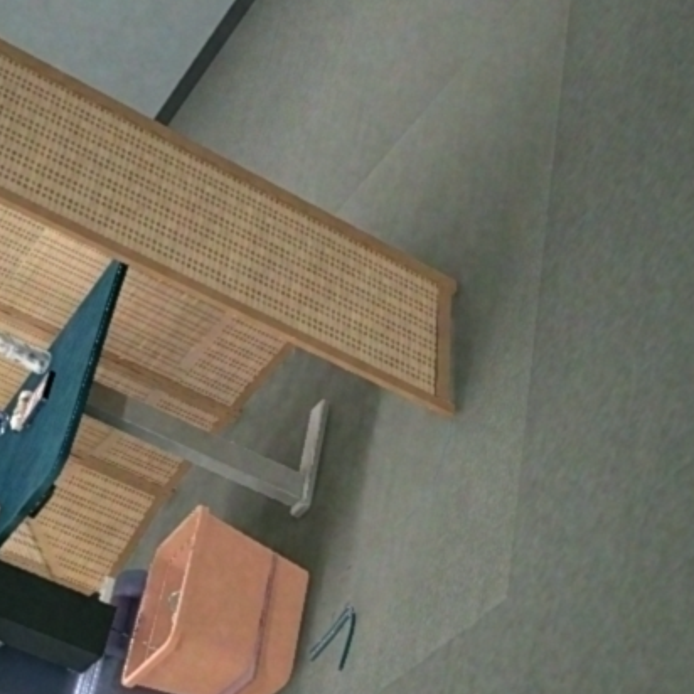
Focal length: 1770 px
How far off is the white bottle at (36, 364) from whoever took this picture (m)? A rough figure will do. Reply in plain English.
I'd estimate 4.8 meters.

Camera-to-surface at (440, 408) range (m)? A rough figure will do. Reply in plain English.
Looks like 4.0 meters.

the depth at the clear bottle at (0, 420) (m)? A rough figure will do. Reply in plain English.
I'd estimate 5.0 meters.

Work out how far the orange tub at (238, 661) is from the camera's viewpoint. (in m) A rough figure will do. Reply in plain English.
The orange tub at (238, 661) sits about 4.2 meters away.

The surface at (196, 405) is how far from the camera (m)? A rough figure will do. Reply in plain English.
Roughly 5.7 meters from the viewpoint.

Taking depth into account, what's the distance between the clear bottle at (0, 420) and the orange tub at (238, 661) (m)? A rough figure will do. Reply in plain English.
It comes to 1.2 meters.

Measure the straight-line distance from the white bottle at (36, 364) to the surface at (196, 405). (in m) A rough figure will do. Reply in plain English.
Around 0.9 meters.

